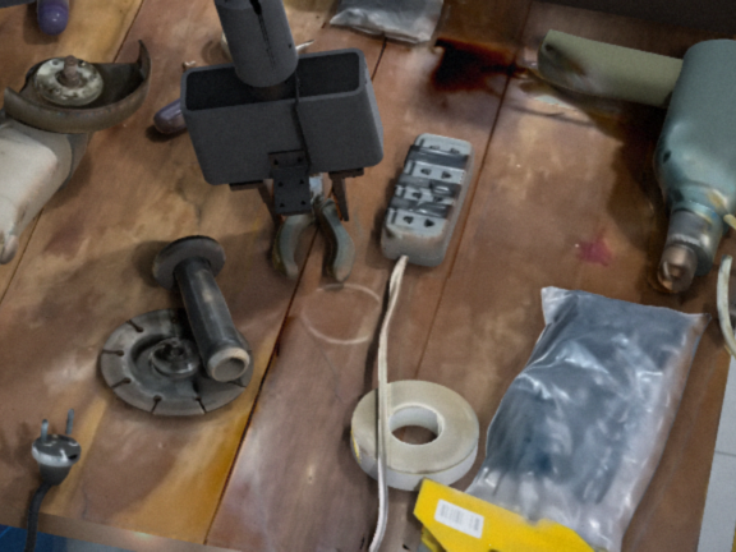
Given 1 m, is the pale green drill at (714, 175) nearer the camera than that?
No.
Find the depth of the tape roll at (463, 442). (in meters) Just the number.
2.01
Tell me how far into the scene the grey power strip at (415, 211) sits, measured from the camera. (in meters) Just the number.
2.17
